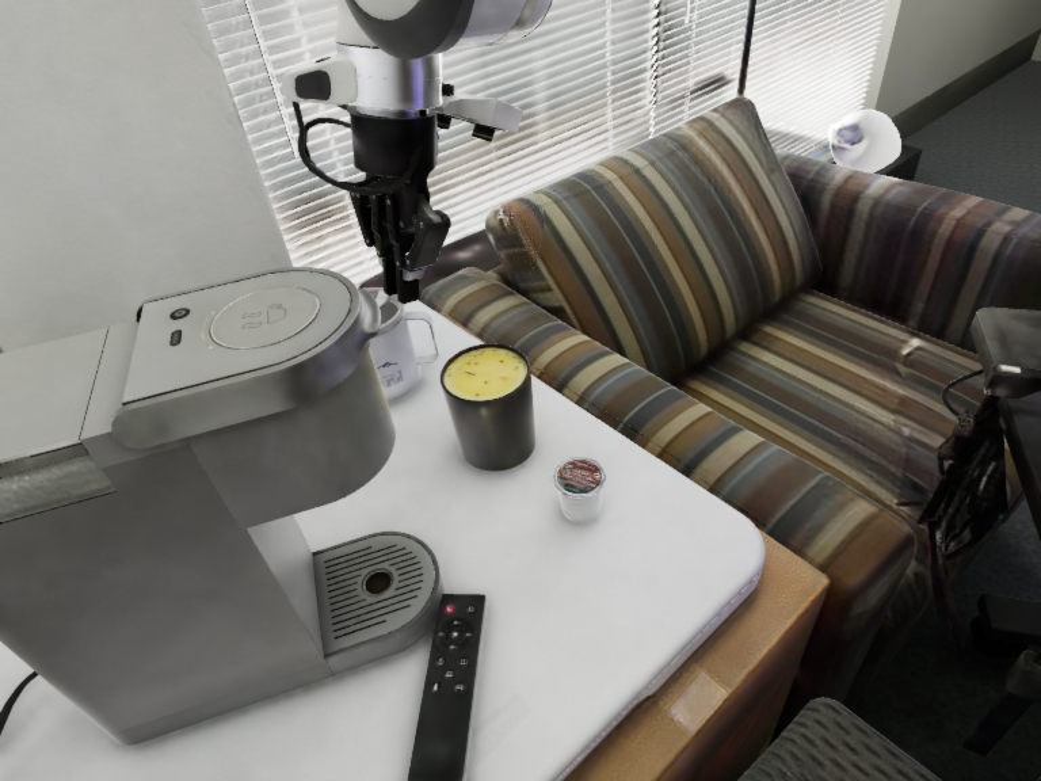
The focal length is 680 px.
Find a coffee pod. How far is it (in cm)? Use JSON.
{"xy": [584, 487], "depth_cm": 61.0}
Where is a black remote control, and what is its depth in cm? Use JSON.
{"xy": [454, 681], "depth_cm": 51.8}
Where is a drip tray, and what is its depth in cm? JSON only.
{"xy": [372, 617], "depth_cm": 54.8}
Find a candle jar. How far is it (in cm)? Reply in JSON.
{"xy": [506, 415], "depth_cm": 64.4}
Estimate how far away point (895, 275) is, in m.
1.20
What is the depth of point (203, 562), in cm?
42.3
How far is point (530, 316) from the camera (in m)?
0.98
